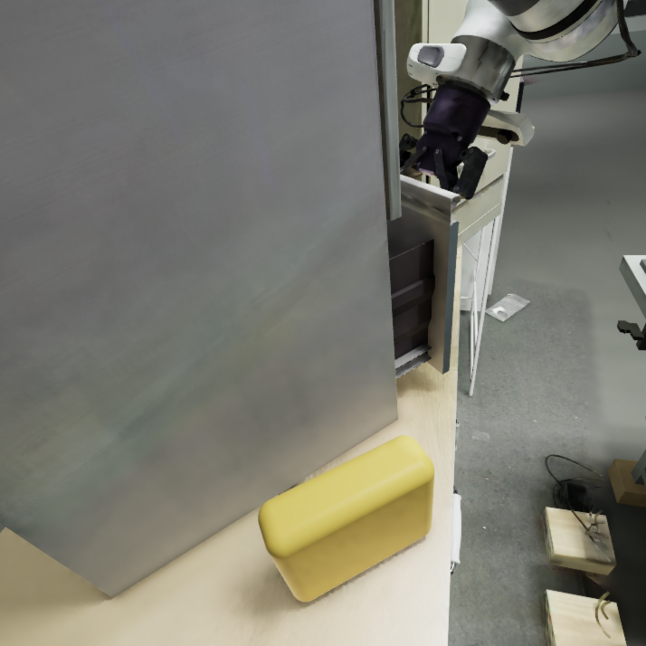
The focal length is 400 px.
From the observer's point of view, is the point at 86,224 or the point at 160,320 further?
the point at 160,320

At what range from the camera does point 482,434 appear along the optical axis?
157.5 centimetres

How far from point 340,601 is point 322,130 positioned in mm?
507

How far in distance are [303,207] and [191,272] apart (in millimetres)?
117

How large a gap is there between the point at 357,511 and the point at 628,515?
1380 millimetres

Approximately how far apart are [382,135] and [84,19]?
0.793 ft

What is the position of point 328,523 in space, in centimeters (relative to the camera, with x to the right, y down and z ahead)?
(0.6, 19.3, 38.1)

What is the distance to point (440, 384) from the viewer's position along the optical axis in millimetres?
686

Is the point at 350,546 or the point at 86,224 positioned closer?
the point at 86,224

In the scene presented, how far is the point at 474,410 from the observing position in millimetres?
1669

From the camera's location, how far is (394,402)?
60.9 cm

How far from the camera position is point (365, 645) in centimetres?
42.8

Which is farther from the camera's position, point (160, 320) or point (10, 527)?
point (10, 527)

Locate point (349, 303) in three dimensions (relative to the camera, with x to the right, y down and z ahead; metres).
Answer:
(0.031, -0.022, 0.458)

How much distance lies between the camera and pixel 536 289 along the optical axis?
2.213 metres

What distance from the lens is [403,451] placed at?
0.421 meters

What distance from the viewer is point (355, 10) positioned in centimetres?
30.6

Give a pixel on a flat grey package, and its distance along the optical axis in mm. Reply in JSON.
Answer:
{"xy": [513, 300], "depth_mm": 2165}
